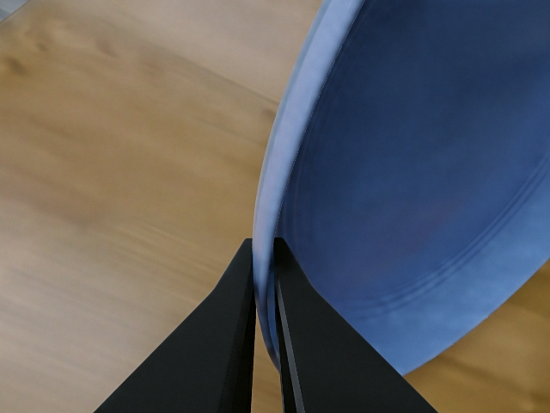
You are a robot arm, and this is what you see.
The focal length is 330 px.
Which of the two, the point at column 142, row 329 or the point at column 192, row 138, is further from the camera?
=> the point at column 192, row 138
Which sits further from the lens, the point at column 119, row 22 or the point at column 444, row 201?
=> the point at column 119, row 22
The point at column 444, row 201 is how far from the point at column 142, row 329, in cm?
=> 20 centimetres
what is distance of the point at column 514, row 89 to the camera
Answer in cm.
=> 15 centimetres
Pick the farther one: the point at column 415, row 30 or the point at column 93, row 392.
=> the point at column 93, row 392
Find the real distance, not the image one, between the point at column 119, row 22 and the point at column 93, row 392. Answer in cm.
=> 33 centimetres
